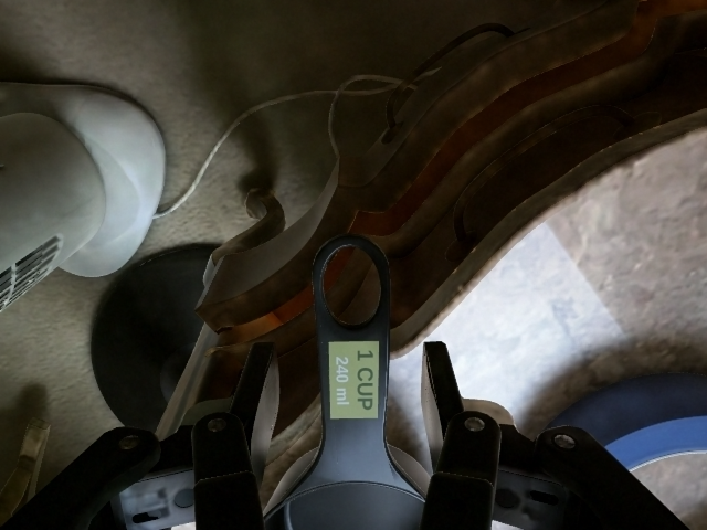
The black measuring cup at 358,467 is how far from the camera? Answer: about 18.7 cm
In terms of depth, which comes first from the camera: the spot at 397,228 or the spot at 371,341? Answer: the spot at 371,341
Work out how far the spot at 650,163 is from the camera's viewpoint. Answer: about 18.7 cm
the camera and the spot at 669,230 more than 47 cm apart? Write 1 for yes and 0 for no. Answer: 0
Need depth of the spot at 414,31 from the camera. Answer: about 68.6 cm
